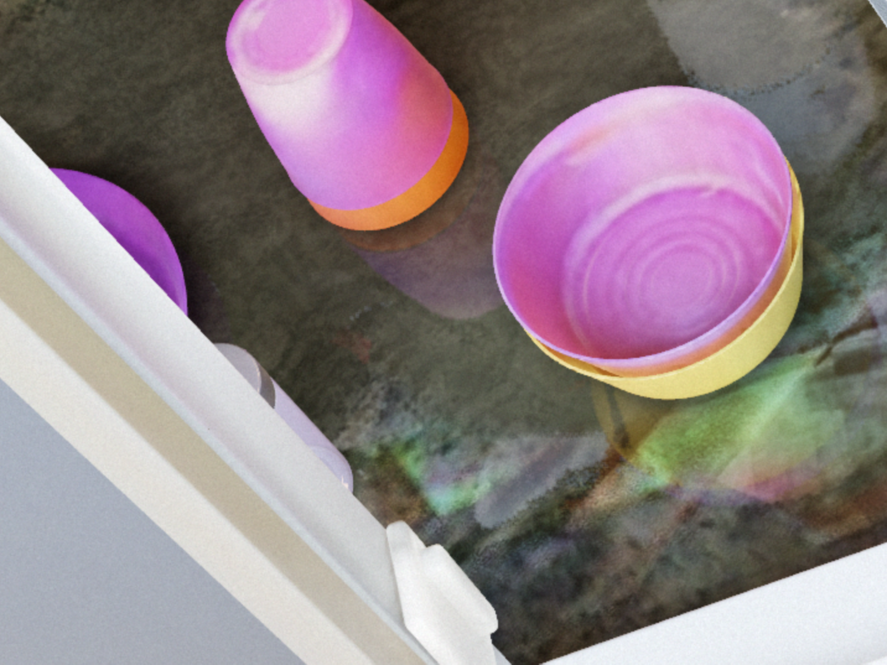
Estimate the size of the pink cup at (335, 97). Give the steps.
Actual size ≈ 10.3 cm
Endpoints: (243, 1), (418, 182)
Apparent size = sqrt((418 - 243)^2 + (182 - 1)^2) = 252 px
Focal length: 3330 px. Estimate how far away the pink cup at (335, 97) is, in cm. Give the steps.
Depth = focal length * actual size / apparent size = 3330 * 10.3 / 252 = 136.1 cm
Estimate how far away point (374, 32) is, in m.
1.322
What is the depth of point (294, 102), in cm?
131.1
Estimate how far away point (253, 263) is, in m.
1.395
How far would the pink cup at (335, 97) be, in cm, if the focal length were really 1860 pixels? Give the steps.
Depth = focal length * actual size / apparent size = 1860 * 10.3 / 252 = 76.0 cm
